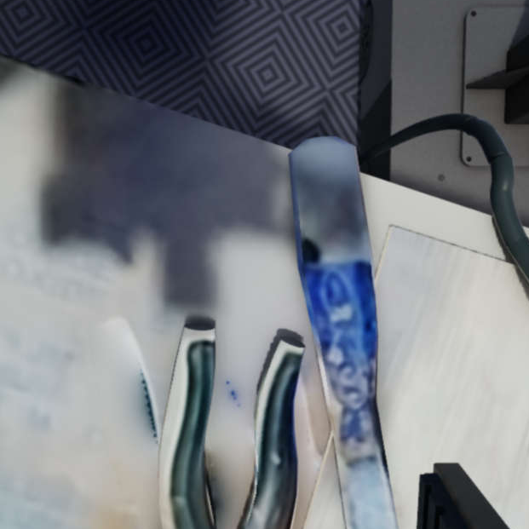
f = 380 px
<question>to point at the dark hose seen at (524, 253) how must the gripper move in left right and up down
Give it in centimeters. Positive means right and down.</question>
<answer>[13.1, -3.0]</answer>
<question>Tell me whether the jaws would still fall short of the blue scraper seen at (340, 323) once pushed 19 cm along their axis.</question>
<answer>No</answer>
<question>Please say if the green handled pliers seen at (186, 423) is on the left or right of the tool.</question>
<answer>left</answer>
<question>need to line the fingers up with the blue scraper seen at (340, 323), which way, left or right?</question>
<answer>right</answer>
<question>Sighting down the gripper, is the surface at (169, 517) within 5 cm of that line?</question>
<answer>No</answer>
<question>Please give the horizontal and the vertical move that line up the jaws with the surface at (475, 120). Give it in centimeters. Count right and down as positive.</question>
<answer>[12.6, -10.1]</answer>
